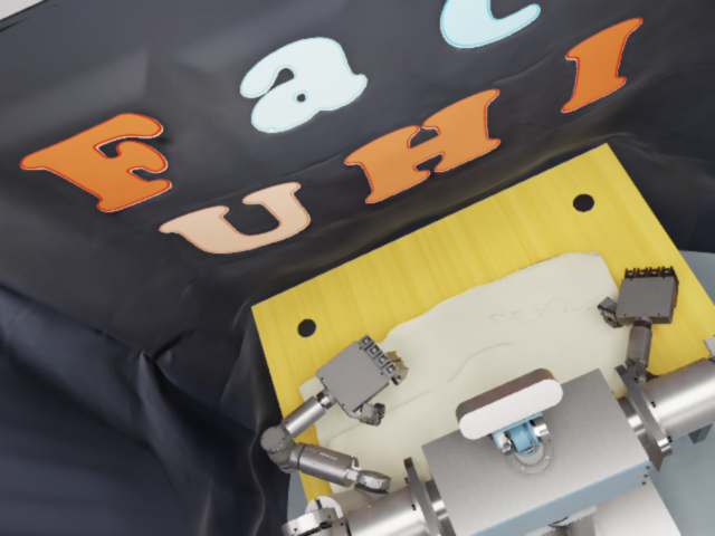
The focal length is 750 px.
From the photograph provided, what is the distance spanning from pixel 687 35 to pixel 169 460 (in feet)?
5.361

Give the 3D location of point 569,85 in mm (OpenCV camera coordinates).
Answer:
(488, -421, 1722)

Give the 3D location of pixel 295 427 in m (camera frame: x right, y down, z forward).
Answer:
(-0.136, 0.349, 1.639)

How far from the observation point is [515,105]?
1.684m

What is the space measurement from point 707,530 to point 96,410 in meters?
1.905

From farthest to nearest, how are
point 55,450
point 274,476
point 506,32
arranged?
point 274,476
point 55,450
point 506,32

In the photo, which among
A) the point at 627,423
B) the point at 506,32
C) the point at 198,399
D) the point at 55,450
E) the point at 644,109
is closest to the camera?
the point at 627,423

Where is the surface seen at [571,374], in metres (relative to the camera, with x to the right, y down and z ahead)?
(0.558, 0.278, 1.948)

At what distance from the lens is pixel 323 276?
7.538ft

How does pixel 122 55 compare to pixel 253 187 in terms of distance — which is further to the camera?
pixel 253 187

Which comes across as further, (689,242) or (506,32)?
(689,242)

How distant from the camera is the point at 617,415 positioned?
118.9cm

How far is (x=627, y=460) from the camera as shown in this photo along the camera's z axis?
115.7cm

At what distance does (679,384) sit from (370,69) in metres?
0.786

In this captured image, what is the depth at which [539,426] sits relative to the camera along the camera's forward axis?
1.084 metres

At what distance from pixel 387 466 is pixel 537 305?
59.9 centimetres

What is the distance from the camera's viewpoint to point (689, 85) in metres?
1.953

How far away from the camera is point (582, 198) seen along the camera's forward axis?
215.4 cm

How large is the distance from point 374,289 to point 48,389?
37.64 inches

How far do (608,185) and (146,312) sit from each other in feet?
4.360

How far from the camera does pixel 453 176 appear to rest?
6.317ft

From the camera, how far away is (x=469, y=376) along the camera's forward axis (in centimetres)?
202.4

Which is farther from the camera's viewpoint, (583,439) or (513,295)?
(513,295)
